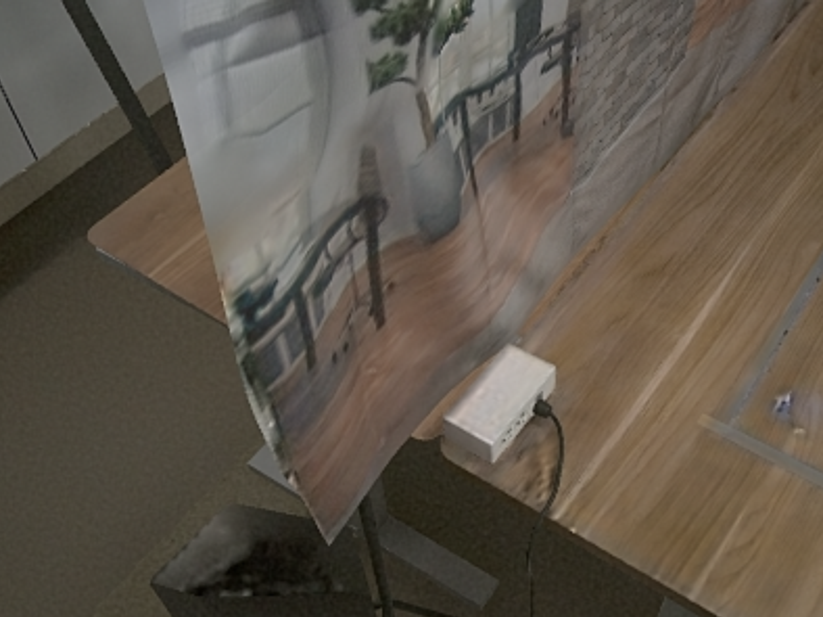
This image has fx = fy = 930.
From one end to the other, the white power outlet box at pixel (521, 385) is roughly 145 millimeters.
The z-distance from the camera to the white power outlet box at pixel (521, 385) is 1105 millimeters.
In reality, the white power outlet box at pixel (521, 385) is 79 millimeters wide.
